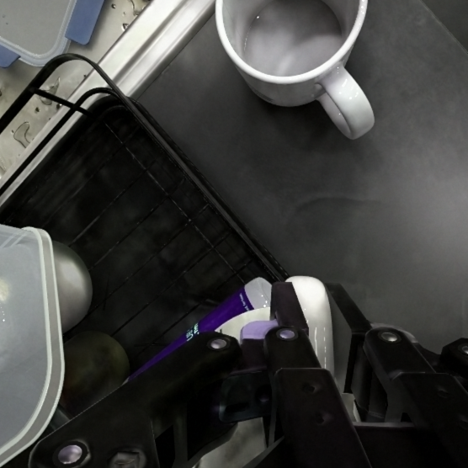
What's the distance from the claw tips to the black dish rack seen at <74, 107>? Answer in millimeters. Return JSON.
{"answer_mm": 239}
